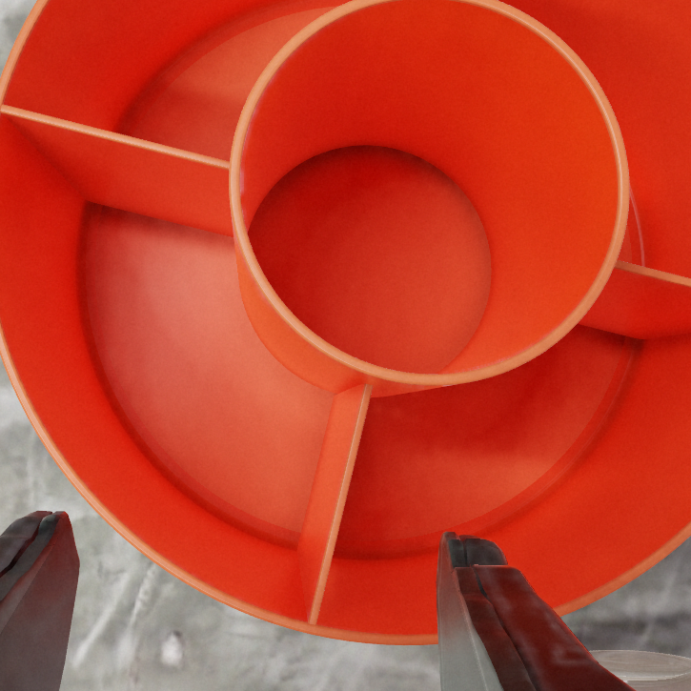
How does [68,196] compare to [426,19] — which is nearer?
[426,19]

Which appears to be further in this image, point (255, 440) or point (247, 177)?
point (255, 440)

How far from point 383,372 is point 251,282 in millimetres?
28

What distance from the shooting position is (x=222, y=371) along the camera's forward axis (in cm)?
28.3

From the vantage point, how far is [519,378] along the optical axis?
28.8cm

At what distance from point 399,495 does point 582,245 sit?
0.09m

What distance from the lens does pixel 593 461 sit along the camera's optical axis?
281 mm

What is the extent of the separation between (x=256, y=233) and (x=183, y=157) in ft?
0.24

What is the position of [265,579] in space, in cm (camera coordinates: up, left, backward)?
(-4.5, 1.5, -23.4)

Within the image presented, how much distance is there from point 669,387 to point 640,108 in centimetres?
6.3

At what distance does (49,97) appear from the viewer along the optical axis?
23.4 cm

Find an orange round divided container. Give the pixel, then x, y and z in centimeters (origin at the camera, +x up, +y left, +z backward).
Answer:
(477,160), at (4.0, -2.9, -26.5)

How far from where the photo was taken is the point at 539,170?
235 millimetres

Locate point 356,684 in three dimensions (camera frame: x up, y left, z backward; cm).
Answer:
(-8.3, -0.3, -30.2)

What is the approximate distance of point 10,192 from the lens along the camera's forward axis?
0.22 metres

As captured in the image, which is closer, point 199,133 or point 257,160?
point 257,160

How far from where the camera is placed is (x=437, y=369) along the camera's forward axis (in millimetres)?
287

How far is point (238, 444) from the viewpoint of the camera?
0.28 metres
